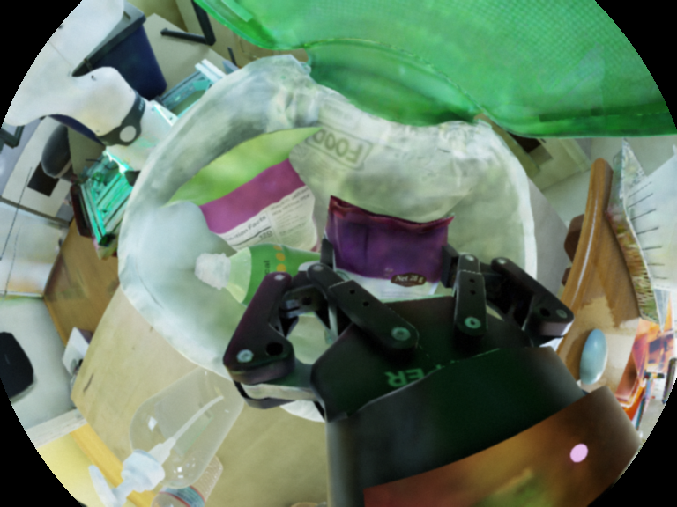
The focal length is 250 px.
Q: the depth at the clear pump bottle at (x=170, y=422) (centimeters)? No need to be exact.
A: 14
Q: What's the depth to the food pouch at (x=241, y=198) (centimeters)? No need to be exact.
A: 17
Q: Measure how much further back the spot at pixel (x=100, y=309) is relative to the spot at pixel (x=273, y=441). Report lengths in centimeters. No need to be exact.
A: 78
